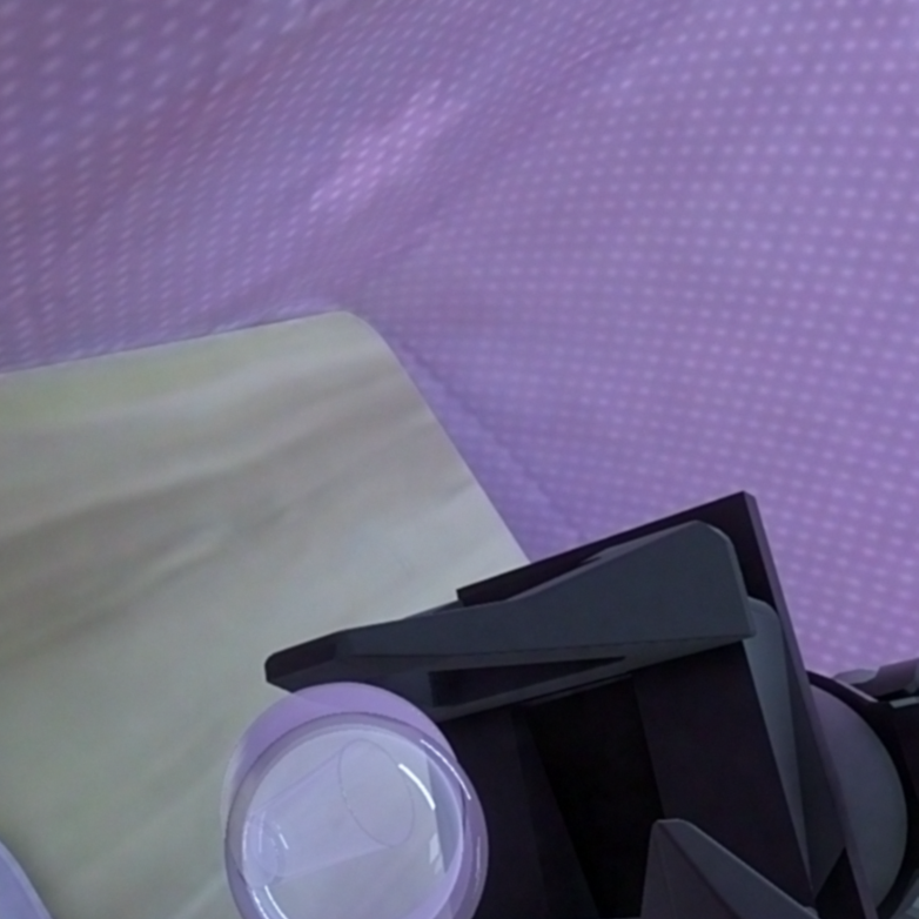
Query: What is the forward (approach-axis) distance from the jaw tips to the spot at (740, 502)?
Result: Approx. 11.0 centimetres.
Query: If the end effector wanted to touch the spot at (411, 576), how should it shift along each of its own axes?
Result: 4.4 centimetres right, 19.0 centimetres down, 39.2 centimetres forward.
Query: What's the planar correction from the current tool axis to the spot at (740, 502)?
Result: 7.8 centimetres right, 1.4 centimetres down.
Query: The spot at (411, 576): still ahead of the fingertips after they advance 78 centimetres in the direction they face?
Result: No.
